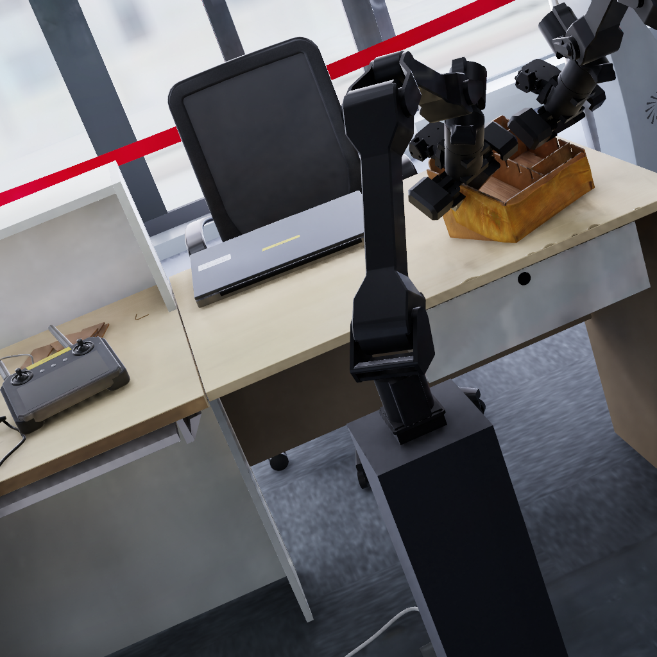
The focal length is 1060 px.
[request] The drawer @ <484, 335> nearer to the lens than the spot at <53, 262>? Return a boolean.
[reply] true
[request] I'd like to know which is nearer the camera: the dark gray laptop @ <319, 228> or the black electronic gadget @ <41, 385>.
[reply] The closer one is the black electronic gadget.
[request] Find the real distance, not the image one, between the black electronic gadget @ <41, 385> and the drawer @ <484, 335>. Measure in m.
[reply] Roughly 0.69 m.
